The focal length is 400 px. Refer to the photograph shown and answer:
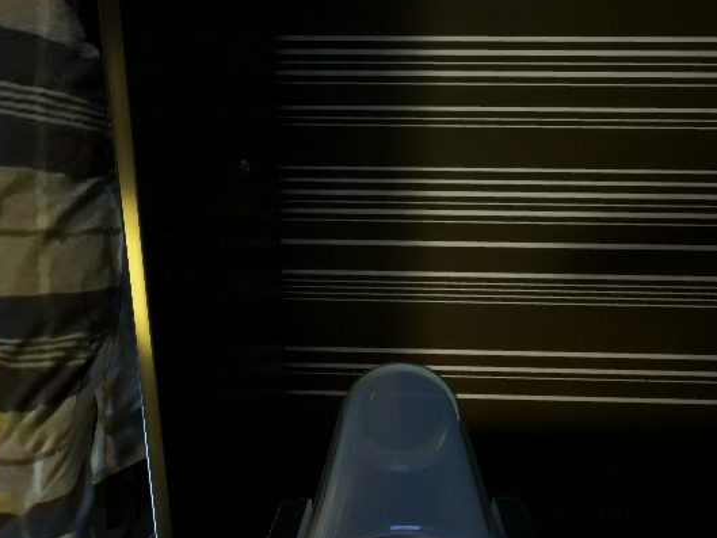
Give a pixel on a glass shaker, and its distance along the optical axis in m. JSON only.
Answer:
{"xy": [405, 430], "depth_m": 0.096}

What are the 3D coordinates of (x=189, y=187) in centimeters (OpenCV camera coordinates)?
(-7.6, -3.7, 19.2)

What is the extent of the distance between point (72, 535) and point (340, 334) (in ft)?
1.930

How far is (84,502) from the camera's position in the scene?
646 mm

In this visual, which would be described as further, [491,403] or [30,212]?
[30,212]

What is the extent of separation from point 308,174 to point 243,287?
0.106 metres

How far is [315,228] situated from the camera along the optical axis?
0.315 metres

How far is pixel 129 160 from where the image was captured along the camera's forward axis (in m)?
0.157

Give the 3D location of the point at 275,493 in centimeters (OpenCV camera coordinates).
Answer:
(-5.3, 15.0, 27.2)

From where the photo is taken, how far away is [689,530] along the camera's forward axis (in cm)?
21.8

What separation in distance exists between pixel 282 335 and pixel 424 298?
0.119 metres

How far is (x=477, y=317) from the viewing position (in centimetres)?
31.0

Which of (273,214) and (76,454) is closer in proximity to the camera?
(273,214)

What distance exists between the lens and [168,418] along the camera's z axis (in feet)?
0.591

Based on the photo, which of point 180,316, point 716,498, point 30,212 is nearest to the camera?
point 180,316

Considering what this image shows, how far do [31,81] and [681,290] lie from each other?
0.724 m

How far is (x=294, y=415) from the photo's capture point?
34.6 centimetres

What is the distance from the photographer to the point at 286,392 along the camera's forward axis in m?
0.343
